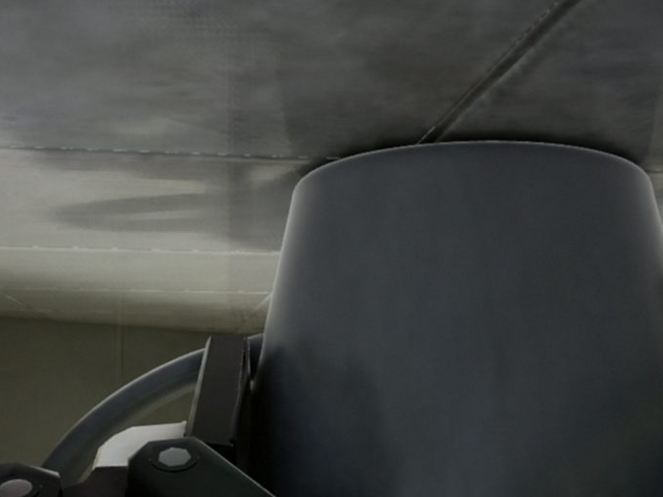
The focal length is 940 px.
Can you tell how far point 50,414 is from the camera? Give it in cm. It's 51.8cm away.
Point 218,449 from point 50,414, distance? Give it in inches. Looks like 16.8in.
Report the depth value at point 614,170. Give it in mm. Approximately 148mm.
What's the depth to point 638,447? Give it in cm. It's about 13.1cm away.
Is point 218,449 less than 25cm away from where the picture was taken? Yes.
